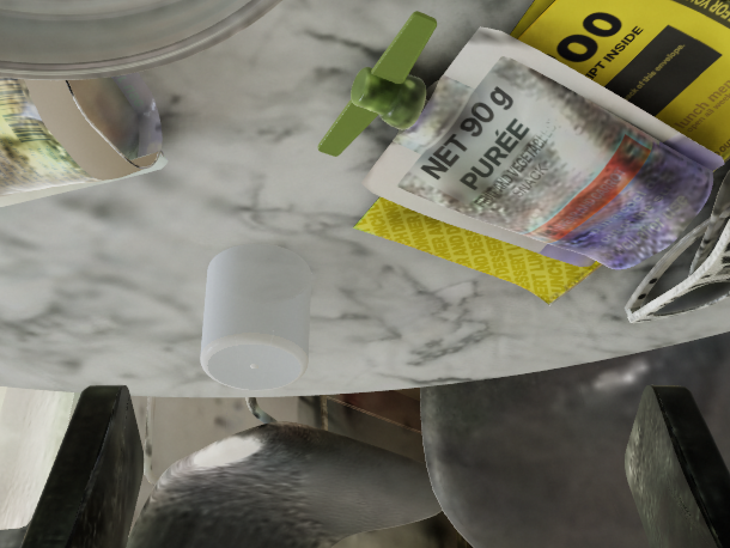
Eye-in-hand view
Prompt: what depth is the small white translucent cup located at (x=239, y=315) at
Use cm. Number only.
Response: 32.6

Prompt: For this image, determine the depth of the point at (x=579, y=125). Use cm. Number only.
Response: 27.1

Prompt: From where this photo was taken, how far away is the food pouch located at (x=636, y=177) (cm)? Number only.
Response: 28.5

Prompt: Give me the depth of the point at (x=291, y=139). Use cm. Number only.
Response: 29.9

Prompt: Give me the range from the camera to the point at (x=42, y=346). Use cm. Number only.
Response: 41.1

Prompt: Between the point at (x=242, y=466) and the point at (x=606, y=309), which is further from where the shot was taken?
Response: point at (x=242, y=466)

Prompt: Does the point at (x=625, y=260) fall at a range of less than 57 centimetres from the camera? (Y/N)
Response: Y.

